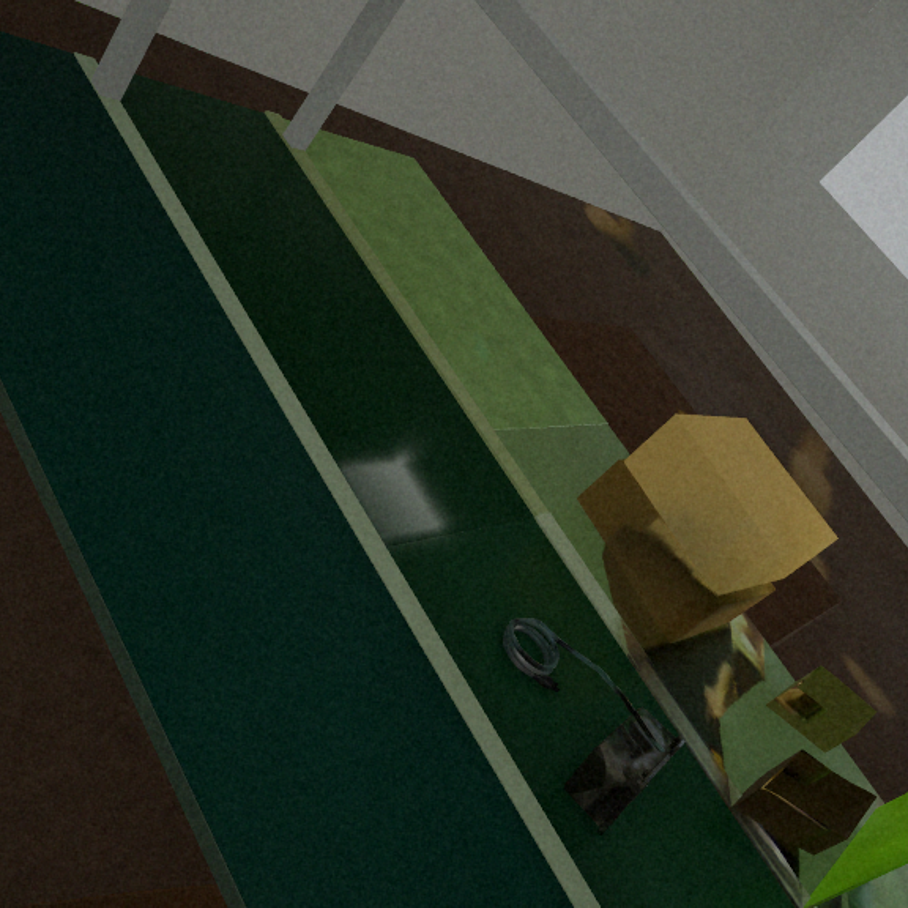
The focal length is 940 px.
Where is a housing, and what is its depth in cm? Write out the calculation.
Position in the image: (606, 784)
Endpoints: (597, 746), (644, 789)
Apparent span = √((644 − 597)² + (789 − 746)²) = 64 px
True span ≈ 8.0 cm
Distance from the camera = focal length × true span / apparent span = 940 × 8.0 / 64 = 117.5 cm
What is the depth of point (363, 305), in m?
1.798
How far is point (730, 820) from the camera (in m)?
1.492
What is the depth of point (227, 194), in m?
1.739
